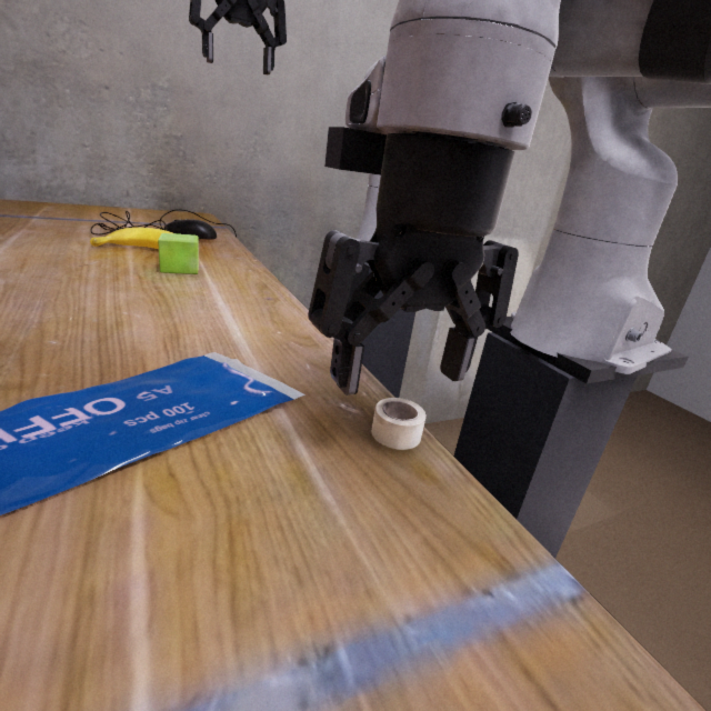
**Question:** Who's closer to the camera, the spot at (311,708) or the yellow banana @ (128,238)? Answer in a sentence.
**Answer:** The spot at (311,708) sits closer.

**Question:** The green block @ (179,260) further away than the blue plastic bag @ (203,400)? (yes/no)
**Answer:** yes

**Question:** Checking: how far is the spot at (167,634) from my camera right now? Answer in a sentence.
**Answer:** It's roughly 7.3 inches from the lens.

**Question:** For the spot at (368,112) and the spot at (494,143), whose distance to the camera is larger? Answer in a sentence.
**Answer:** The spot at (368,112) is the more distant one.

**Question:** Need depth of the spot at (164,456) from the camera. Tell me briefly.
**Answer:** Roughly 11.4 inches.

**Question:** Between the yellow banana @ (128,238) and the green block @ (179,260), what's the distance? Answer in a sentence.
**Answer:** It's about 7.4 inches.

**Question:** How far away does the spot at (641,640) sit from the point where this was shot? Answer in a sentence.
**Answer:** The depth is 45.5 inches.

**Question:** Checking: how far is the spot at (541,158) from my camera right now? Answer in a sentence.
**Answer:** I'd estimate 64.9 inches.

